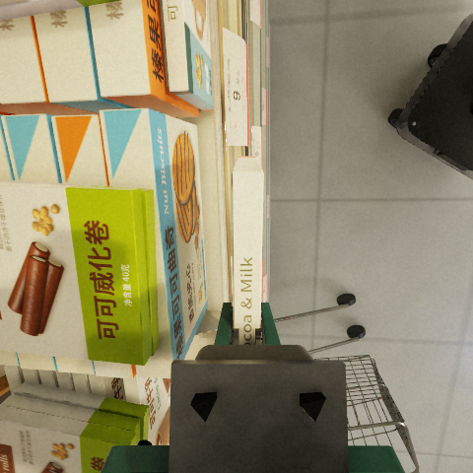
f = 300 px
sideways and vertical correction to aim the gripper at the biscuit box at (x=70, y=33)?
Left 86 mm, up 137 mm.
tcp to the biscuit box at (x=70, y=33) along the approach axis, how far
~42 mm.
